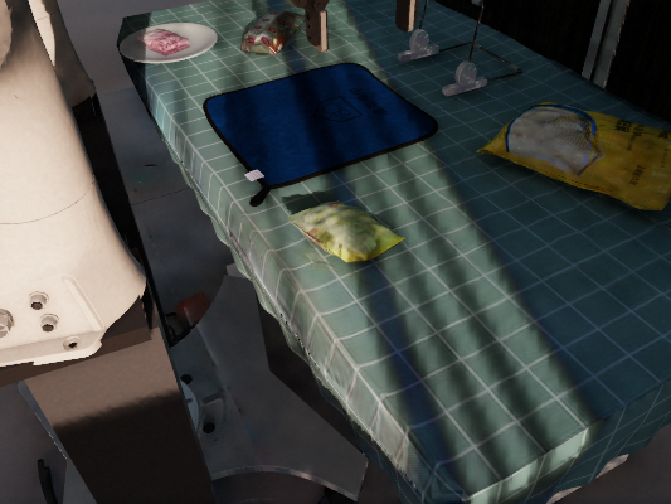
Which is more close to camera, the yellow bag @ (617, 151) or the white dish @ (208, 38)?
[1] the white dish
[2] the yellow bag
2
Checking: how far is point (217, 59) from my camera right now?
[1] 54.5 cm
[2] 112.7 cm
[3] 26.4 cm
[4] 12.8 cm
2
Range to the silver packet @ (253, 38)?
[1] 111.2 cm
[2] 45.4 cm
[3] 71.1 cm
1
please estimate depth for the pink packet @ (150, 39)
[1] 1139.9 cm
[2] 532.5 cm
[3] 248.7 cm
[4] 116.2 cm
4
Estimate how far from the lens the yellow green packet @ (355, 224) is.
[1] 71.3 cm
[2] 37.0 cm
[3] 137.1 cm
1
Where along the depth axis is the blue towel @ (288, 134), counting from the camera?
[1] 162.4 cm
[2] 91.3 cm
2
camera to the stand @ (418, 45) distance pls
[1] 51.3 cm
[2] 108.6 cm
2
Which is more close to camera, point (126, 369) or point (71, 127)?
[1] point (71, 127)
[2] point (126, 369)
1
